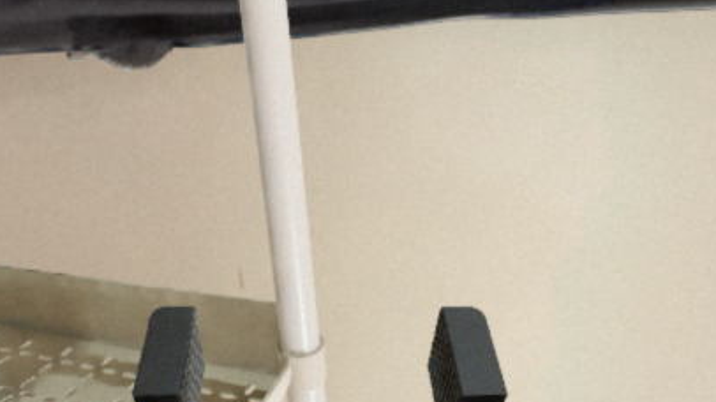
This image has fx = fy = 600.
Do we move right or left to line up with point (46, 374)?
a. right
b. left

b

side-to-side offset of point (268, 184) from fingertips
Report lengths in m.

Left by 0.017m

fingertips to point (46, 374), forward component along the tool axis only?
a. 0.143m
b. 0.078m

a

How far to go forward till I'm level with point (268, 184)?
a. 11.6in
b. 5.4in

b

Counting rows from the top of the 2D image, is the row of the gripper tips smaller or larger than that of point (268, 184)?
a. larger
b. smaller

a

